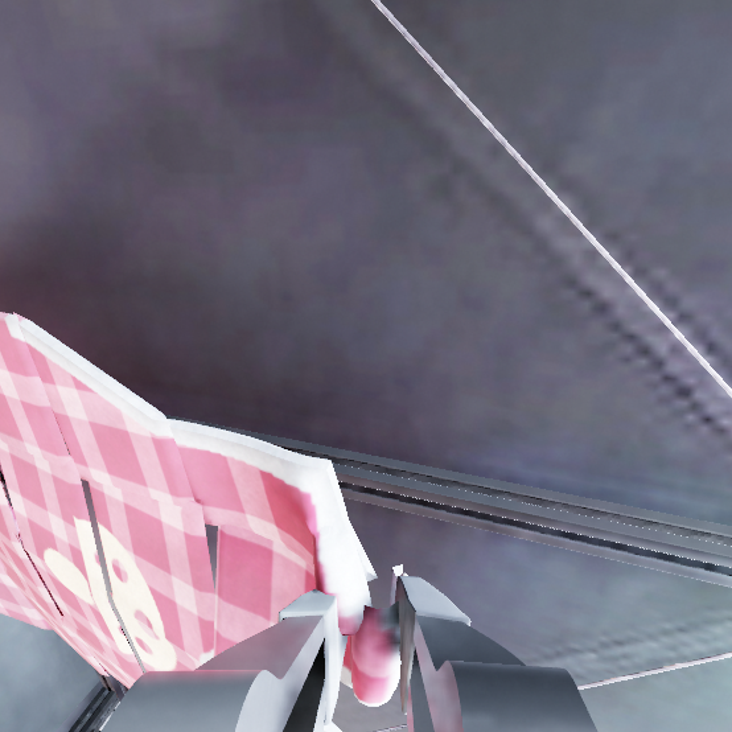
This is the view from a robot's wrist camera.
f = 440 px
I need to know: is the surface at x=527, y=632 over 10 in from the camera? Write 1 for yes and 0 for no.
1
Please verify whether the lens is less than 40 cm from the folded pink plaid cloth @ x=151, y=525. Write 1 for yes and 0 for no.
1
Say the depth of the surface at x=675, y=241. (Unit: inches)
Looks like 6.6 in.
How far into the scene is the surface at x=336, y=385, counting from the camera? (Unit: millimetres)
That's 277 mm.
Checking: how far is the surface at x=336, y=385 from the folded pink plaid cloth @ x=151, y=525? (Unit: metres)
Somewhere around 0.117 m.
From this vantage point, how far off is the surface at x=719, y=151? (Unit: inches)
The depth is 5.7 in.
